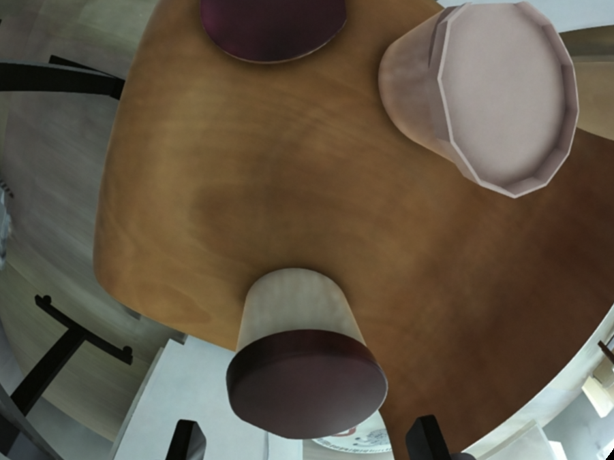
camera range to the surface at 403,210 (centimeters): 20.1
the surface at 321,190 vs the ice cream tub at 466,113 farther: surface at 321,190
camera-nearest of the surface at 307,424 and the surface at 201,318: surface at 307,424
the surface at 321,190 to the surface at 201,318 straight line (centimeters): 15.4
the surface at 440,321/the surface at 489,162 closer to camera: surface at 489,162
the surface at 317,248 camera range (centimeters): 20.8
